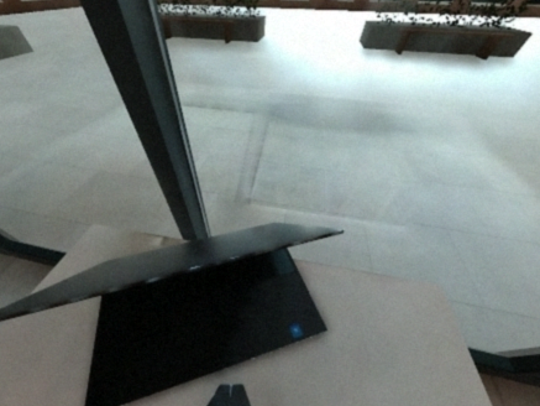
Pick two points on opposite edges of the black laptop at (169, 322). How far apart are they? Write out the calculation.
Real span ≈ 21.3 cm
Opposite edges: (144, 252), (190, 381)
Apparent span = √((190 − 144)² + (381 − 252)²) = 137 px
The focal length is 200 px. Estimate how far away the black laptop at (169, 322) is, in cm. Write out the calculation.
Depth = focal length × real span / apparent span = 200 × 21.3 / 137 = 31.1 cm
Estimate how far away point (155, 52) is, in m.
0.28
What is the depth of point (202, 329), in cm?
32.9
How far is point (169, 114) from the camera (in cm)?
33.8
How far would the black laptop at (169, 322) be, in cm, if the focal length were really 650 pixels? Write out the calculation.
Depth = focal length × real span / apparent span = 650 × 21.3 / 137 = 101.1 cm
